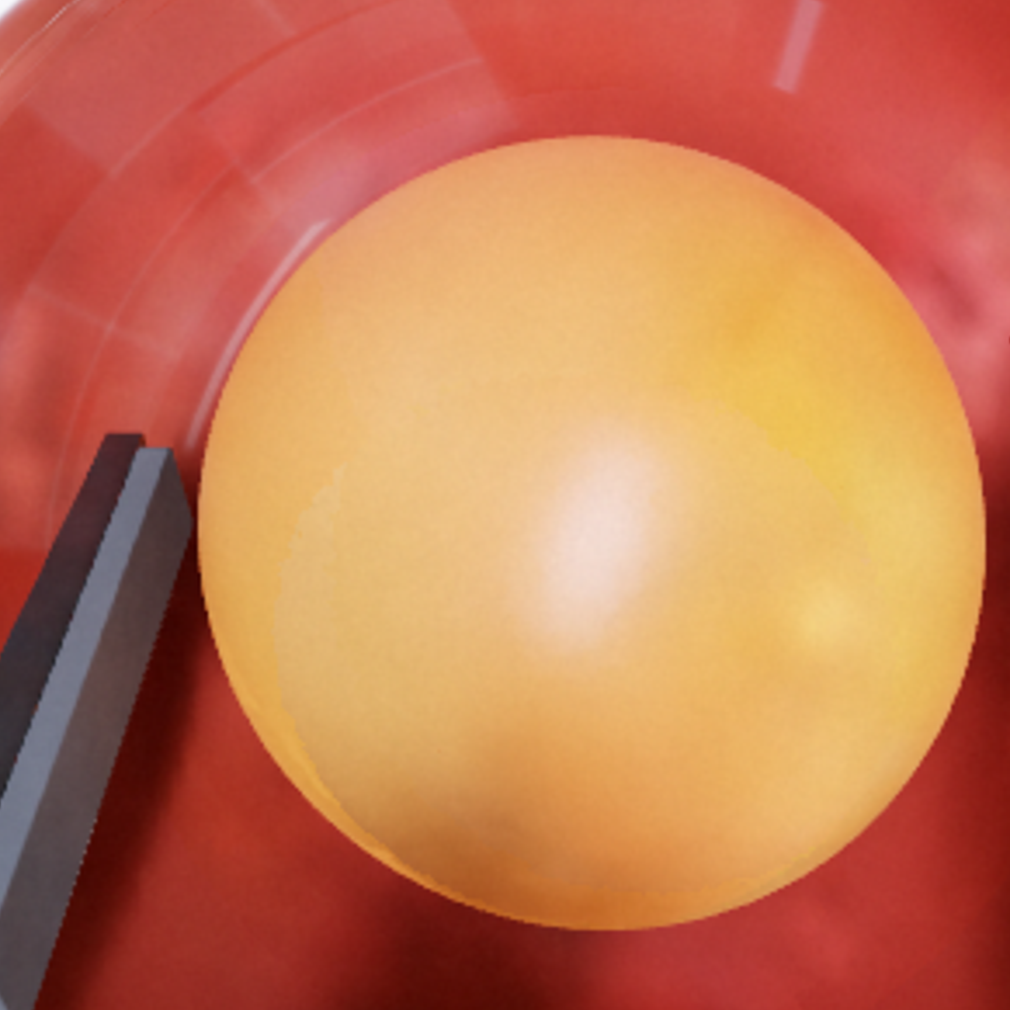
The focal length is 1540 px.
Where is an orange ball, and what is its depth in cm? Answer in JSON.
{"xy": [515, 650], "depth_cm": 11.8}
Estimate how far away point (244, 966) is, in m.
0.167
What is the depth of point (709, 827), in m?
0.126
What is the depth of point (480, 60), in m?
0.183
